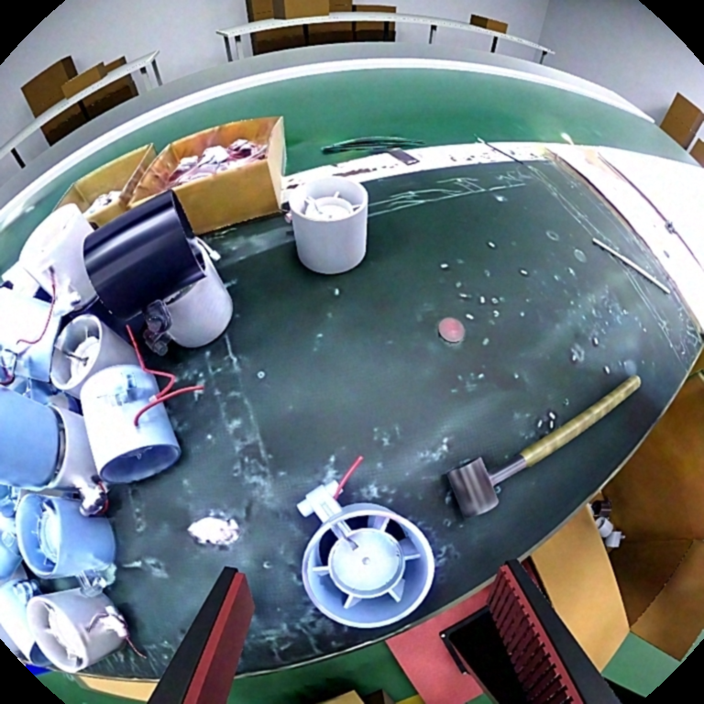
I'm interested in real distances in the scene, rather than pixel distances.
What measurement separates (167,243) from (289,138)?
1.184ft

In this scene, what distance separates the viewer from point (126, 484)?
0.167 metres

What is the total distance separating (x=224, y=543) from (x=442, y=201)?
0.344 m

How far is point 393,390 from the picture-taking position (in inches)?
7.87

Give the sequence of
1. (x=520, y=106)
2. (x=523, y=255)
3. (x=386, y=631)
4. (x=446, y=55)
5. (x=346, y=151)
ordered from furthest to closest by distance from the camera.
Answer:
(x=446, y=55)
(x=520, y=106)
(x=346, y=151)
(x=523, y=255)
(x=386, y=631)

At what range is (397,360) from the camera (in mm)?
209

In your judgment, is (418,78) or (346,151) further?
(418,78)

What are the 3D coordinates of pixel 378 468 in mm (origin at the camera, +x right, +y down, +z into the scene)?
(16, 70, 179)

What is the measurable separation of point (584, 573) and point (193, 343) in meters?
0.753

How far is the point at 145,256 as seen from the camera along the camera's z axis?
12.2 centimetres

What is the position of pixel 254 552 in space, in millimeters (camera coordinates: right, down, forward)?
(-59, 120, 155)

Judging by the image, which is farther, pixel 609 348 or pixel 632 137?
pixel 632 137

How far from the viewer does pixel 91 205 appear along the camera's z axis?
309 mm

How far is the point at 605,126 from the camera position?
58.0 centimetres

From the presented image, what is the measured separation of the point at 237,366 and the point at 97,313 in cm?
11.7

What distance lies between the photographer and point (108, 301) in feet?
0.402

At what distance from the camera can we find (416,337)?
217mm
